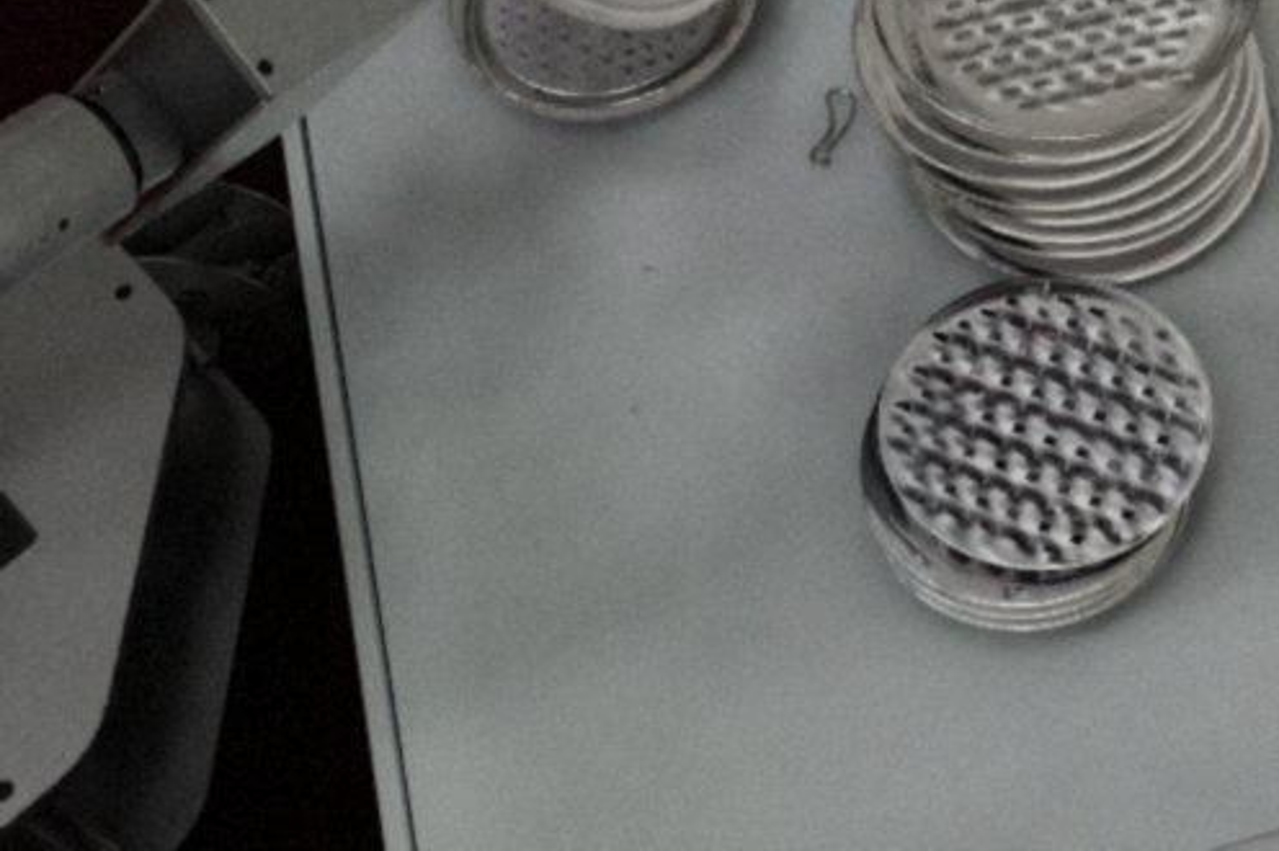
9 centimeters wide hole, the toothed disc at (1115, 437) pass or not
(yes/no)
No.

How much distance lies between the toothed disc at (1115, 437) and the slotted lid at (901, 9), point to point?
About 20.1 centimeters.

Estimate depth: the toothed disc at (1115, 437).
About 76.8 centimeters.

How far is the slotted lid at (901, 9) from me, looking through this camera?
About 85.5 centimeters.

